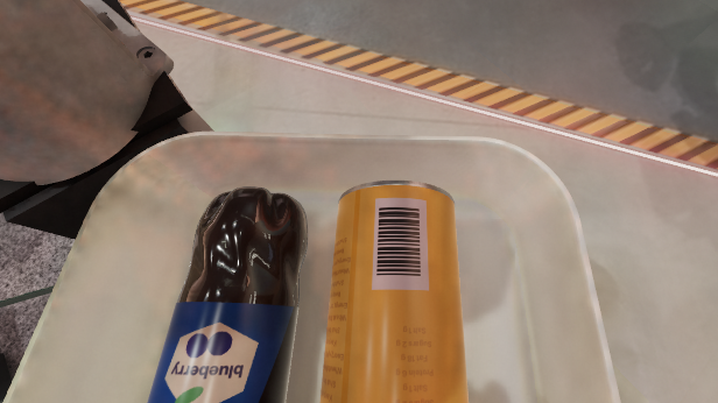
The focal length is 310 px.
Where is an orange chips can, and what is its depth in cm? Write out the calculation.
Position in the image: (393, 295)
Edges: (327, 324), (462, 324)
Apparent span = 462 - 327 = 135 px
Physical span ≈ 6.2 cm
Distance = focal length * physical span / apparent span = 310 * 6.2 / 135 = 14.2 cm
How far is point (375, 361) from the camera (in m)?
0.122
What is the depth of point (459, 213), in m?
0.239
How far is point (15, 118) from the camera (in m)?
0.204
